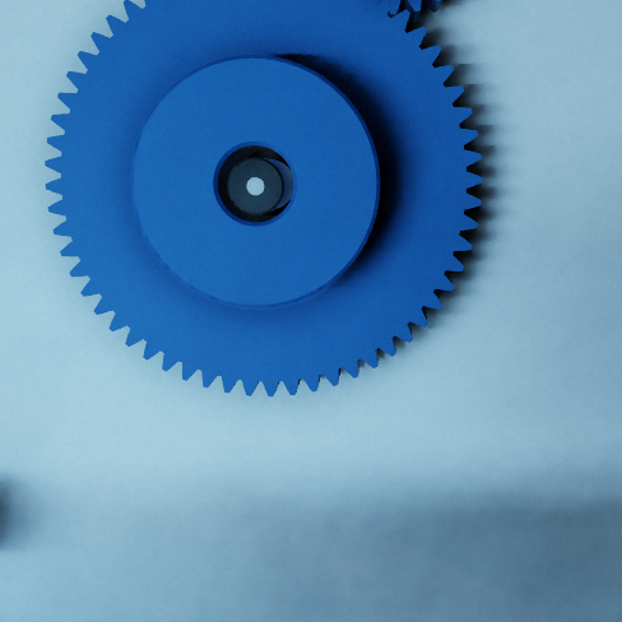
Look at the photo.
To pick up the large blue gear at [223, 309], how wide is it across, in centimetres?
6.0 centimetres
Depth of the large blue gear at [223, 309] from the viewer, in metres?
0.150 metres
